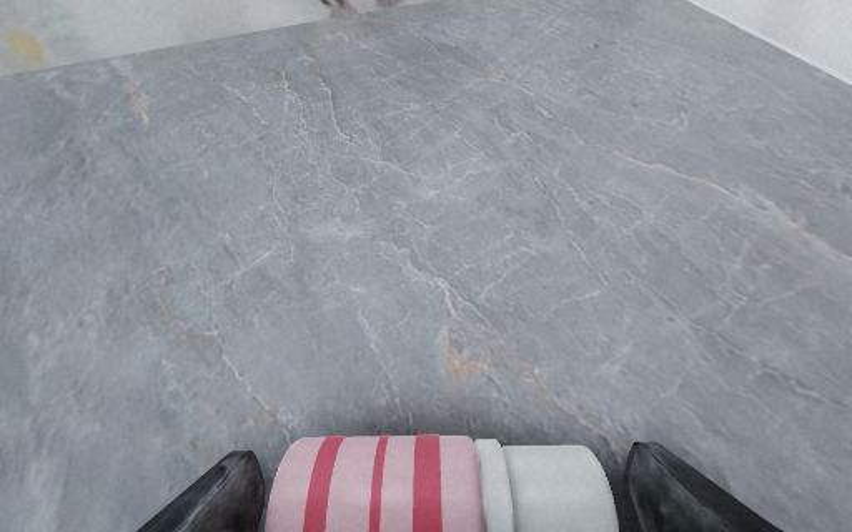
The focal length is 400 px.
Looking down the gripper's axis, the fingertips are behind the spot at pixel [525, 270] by 0.071 m.
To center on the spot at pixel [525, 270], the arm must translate right.
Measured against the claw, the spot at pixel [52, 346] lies left.
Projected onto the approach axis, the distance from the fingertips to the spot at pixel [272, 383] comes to 0.033 m.
